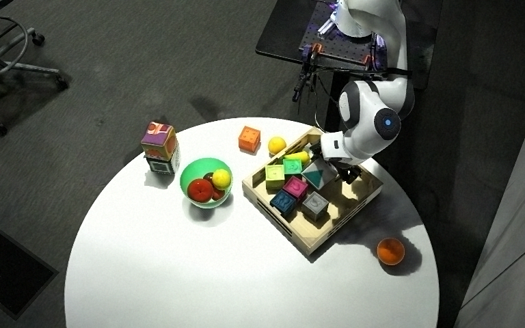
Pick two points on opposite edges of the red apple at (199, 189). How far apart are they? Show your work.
Real span ≈ 7.4 cm
Edges: (188, 184), (212, 196)
Apparent span = √((212 − 188)² + (196 − 184)²) = 27 px
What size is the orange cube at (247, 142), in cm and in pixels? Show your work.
Real span ≈ 7.4 cm
Edges: (245, 150), (252, 128)
Apparent span = √((252 − 245)² + (150 − 128)²) = 23 px
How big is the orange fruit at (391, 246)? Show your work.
Real span ≈ 7.1 cm
Edges: (391, 237), (391, 264)
Apparent span = 264 − 237 = 27 px
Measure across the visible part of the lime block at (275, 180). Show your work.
Real span ≈ 7.2 cm
Edges: (275, 165), (275, 189)
Apparent span = 189 − 165 = 24 px
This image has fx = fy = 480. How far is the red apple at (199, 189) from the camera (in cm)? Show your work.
Distance from the camera = focal length × real span ÷ apparent span = 480 × 7.4 ÷ 27 = 131.6 cm
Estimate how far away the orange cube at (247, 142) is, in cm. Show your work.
Distance from the camera = focal length × real span ÷ apparent span = 480 × 7.4 ÷ 23 = 154.4 cm
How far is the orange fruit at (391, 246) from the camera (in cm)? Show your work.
Distance from the camera = focal length × real span ÷ apparent span = 480 × 7.1 ÷ 27 = 126.2 cm
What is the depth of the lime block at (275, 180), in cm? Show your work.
Distance from the camera = focal length × real span ÷ apparent span = 480 × 7.2 ÷ 24 = 144.0 cm
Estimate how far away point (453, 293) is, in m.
2.014
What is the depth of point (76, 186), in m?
2.301
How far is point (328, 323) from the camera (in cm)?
122.1
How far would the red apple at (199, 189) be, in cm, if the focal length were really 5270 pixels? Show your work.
Distance from the camera = focal length × real span ÷ apparent span = 5270 × 7.4 ÷ 27 = 1444.4 cm
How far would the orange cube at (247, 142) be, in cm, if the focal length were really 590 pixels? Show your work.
Distance from the camera = focal length × real span ÷ apparent span = 590 × 7.4 ÷ 23 = 189.8 cm
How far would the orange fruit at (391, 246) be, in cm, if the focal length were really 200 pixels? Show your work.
Distance from the camera = focal length × real span ÷ apparent span = 200 × 7.1 ÷ 27 = 52.6 cm
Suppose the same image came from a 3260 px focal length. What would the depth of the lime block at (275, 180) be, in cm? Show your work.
Distance from the camera = focal length × real span ÷ apparent span = 3260 × 7.2 ÷ 24 = 978.0 cm
